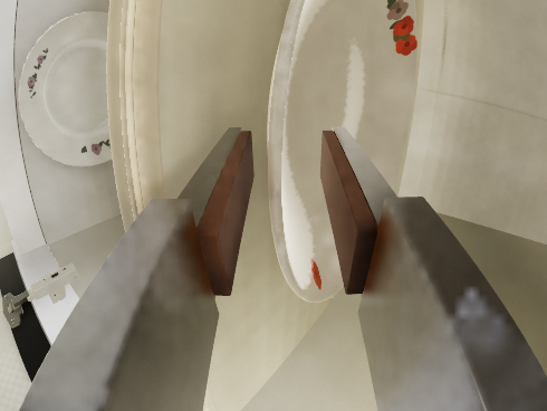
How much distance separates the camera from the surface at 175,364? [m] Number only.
0.029
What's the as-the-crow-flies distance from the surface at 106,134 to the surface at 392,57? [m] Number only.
0.372
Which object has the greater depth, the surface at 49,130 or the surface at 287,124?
surface at 49,130
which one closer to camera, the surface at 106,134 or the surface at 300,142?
surface at 300,142
